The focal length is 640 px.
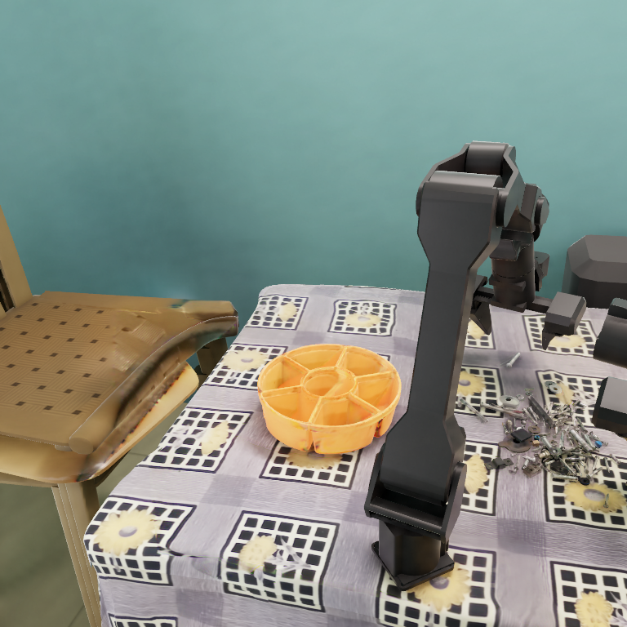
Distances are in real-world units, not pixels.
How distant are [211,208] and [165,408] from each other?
0.717 metres

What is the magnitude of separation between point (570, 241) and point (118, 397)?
104.1cm

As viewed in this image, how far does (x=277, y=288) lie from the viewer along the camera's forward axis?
4.207 feet

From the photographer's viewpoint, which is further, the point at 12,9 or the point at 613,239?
the point at 12,9

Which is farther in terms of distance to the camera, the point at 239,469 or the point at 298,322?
the point at 298,322

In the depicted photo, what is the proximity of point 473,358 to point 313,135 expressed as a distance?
73.3cm

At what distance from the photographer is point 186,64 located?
1.510 m

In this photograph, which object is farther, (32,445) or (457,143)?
(457,143)

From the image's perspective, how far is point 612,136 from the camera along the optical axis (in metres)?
1.333

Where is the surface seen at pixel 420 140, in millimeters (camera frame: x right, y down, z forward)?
(241, -391, 1444)

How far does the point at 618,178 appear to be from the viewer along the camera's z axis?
1.366m

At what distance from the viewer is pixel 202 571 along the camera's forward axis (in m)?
0.693

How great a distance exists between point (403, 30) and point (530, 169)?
1.330 ft

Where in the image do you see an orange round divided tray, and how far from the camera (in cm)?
(328,376), 91.8 cm

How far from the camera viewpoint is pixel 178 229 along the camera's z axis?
1.723 meters

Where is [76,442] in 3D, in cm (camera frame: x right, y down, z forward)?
(-34.2, 18.7, 92.1)

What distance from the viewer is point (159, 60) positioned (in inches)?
60.02

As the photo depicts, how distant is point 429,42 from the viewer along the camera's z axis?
1.347 m
